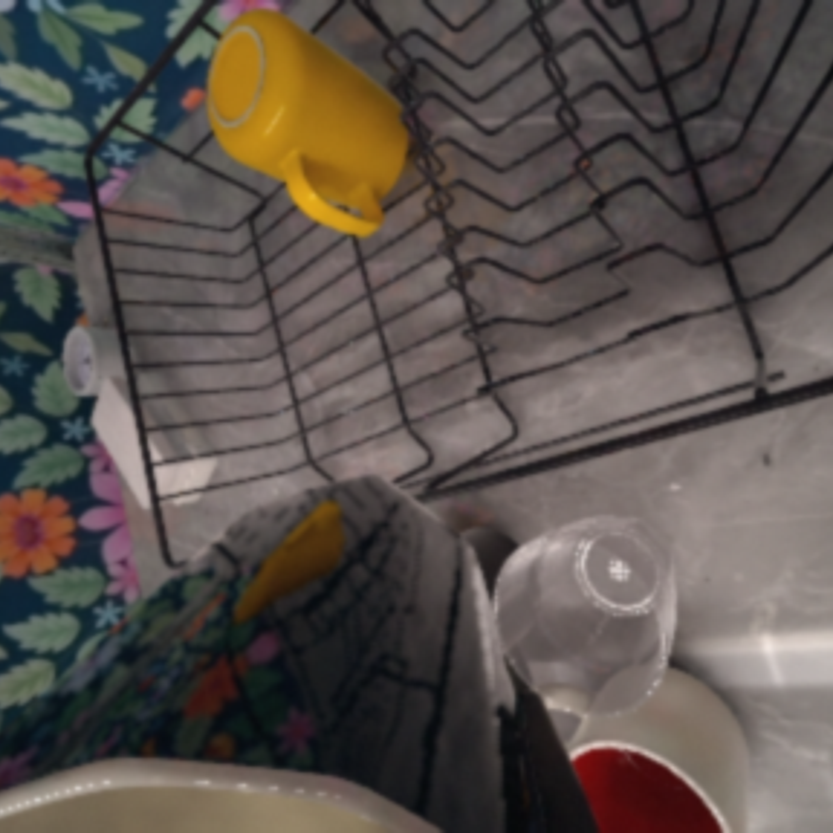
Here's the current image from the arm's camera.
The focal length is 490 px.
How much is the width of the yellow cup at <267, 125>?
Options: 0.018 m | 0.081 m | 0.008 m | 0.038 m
0.081 m

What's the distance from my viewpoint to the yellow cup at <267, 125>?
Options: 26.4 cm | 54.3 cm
26.4 cm

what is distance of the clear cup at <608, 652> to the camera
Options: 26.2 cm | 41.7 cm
26.2 cm

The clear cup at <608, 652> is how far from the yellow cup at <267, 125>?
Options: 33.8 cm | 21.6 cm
33.8 cm

